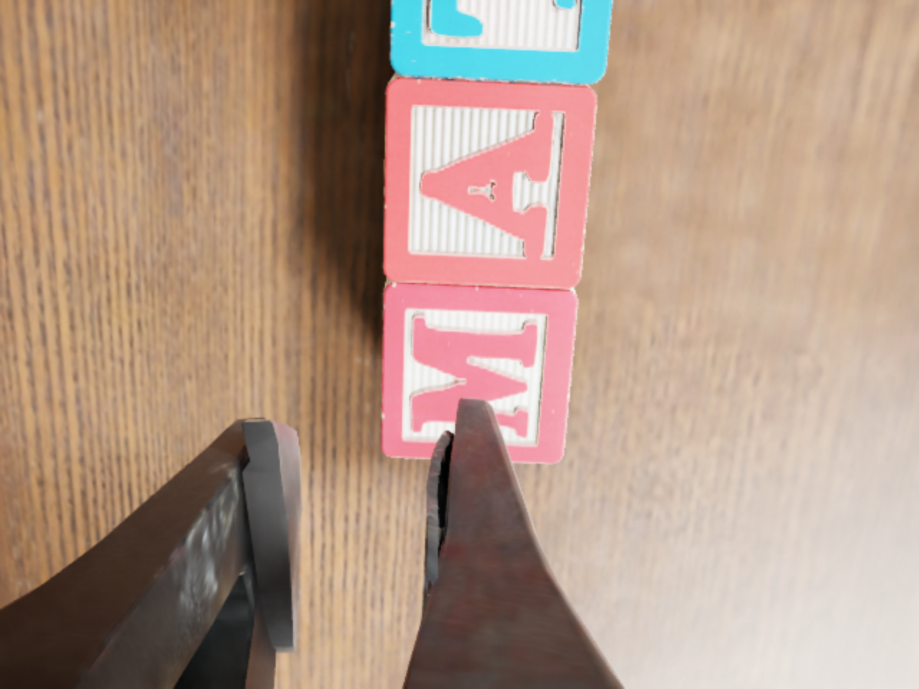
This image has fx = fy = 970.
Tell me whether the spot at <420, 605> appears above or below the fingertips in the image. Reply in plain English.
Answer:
The spot at <420, 605> appears below the fingertips in the image.
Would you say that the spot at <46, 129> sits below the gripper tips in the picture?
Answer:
No.
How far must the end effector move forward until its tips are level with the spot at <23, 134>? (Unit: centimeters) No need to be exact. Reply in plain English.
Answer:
The remaining forward travel before the fingers are even with the spot at <23, 134> is 9 centimeters.
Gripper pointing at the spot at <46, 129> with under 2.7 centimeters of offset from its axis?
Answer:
no
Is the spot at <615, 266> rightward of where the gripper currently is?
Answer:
yes
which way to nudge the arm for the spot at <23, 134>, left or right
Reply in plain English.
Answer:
Relative to the end effector, the spot at <23, 134> falls on the left.
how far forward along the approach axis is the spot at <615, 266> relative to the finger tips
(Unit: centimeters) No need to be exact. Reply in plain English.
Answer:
To be level with the spot at <615, 266>, the gripper must still advance 8 centimeters.
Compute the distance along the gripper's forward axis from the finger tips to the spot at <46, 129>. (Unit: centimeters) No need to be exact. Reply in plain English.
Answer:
The approach-axis offset between the TCP and the spot at <46, 129> is 9 centimeters.
